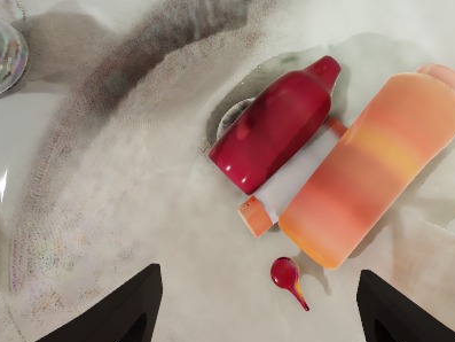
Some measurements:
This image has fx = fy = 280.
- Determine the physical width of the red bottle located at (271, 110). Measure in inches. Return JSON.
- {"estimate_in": 3.0}
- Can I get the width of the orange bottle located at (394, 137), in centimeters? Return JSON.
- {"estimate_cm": 7.1}
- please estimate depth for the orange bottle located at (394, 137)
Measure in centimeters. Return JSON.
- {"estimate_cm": 23.9}
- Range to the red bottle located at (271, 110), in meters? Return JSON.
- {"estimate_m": 0.300}
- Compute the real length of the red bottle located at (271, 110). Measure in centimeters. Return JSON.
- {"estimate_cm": 17.7}
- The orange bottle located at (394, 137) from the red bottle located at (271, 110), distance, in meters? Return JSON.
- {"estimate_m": 0.122}
